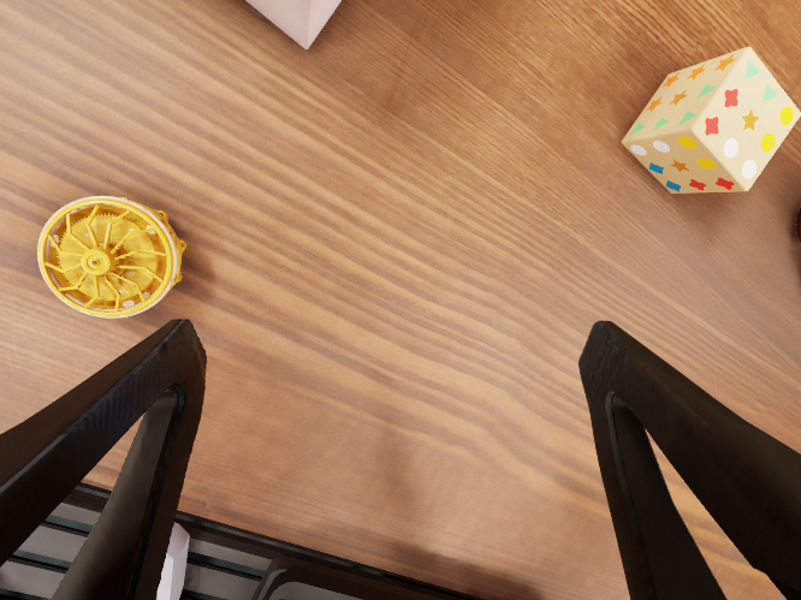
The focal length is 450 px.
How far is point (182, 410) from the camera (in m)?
0.093
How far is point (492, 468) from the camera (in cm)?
27.8
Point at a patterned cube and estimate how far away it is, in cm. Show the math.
Location: (728, 136)
Opposite edges: (660, 85), (768, 161)
Size in the image = √((768 − 660)² + (161 − 85)²) = 132 px
Real size ≈ 7.0 cm
Depth = focal length × real size ÷ size in the image = 450 × 7.0 ÷ 132 = 23.9 cm
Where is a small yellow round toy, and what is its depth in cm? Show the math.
Location: (75, 253)
Opposite edges: (103, 317), (118, 197)
Size in the image = √((118 − 103)² + (317 − 197)²) = 121 px
Real size ≈ 5.0 cm
Depth = focal length × real size ÷ size in the image = 450 × 5.0 ÷ 121 = 18.6 cm
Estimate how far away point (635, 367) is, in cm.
7.9
